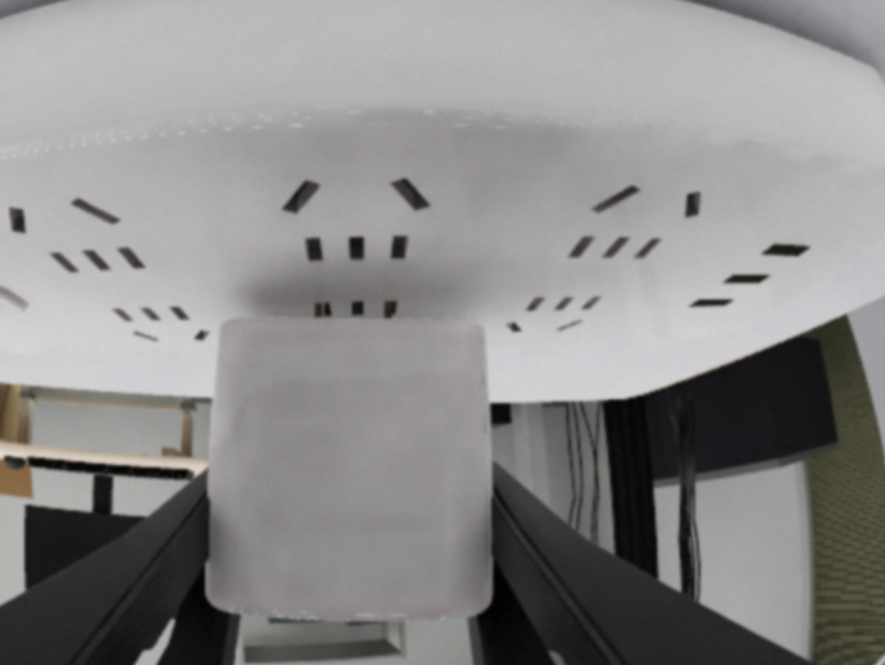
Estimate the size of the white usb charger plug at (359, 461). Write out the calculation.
Physical size ≈ 4.5 cm
Endpoints: (209, 461), (490, 461)
Apparent size = 490 − 209 = 281 px
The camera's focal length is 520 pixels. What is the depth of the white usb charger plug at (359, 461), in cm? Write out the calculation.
Distance = focal length × physical size ÷ apparent size = 520 × 4.5 ÷ 281 = 8.3 cm
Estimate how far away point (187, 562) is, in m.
0.065
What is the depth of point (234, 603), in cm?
7.0
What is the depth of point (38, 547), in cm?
129.8
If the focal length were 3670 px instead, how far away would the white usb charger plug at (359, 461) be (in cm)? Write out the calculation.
Distance = focal length × physical size ÷ apparent size = 3670 × 4.5 ÷ 281 = 58.8 cm
